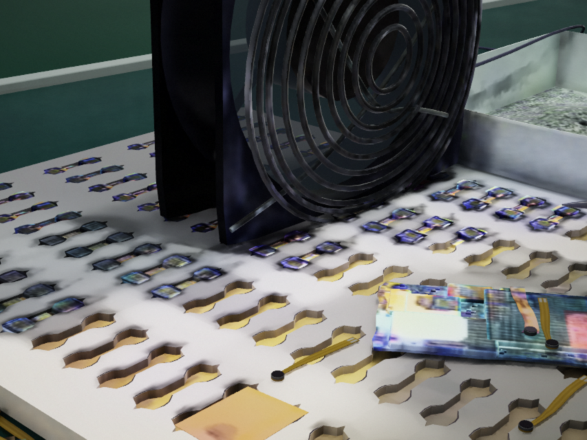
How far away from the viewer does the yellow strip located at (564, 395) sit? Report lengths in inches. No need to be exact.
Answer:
Close to 11 inches.
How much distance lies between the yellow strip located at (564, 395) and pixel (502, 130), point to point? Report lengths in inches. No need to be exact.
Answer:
Best guess: 7 inches.
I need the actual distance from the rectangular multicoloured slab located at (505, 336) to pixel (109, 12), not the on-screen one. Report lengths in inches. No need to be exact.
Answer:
approx 24 inches
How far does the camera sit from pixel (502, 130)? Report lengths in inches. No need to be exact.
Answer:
It's about 17 inches away.
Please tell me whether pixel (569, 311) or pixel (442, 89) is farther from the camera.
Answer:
I'd go with pixel (442, 89).
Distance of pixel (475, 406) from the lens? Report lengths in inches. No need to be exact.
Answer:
It's about 11 inches away.
